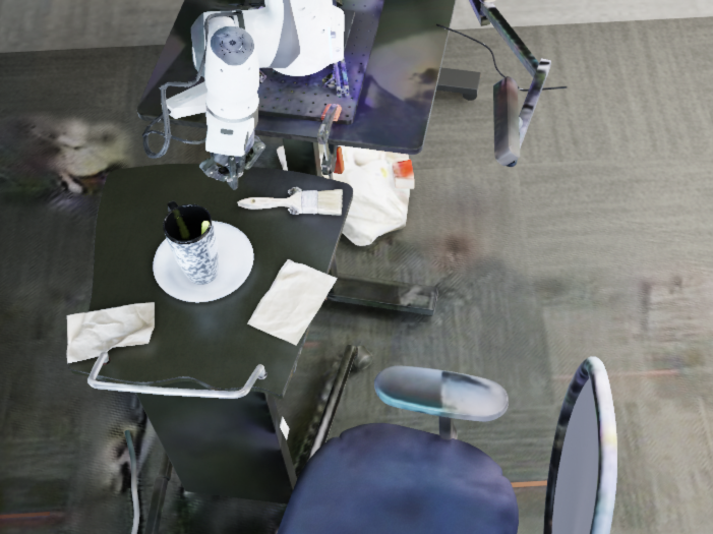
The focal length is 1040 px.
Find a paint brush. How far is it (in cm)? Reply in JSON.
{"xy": [297, 205], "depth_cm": 207.4}
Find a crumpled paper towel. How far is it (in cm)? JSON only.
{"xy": [88, 329], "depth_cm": 192.1}
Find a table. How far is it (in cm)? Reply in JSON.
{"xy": [200, 427], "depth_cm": 210.4}
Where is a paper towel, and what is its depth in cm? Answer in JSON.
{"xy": [286, 296], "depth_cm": 196.7}
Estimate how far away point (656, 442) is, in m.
2.550
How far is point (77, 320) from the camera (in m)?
1.929
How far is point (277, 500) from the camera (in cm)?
238.0
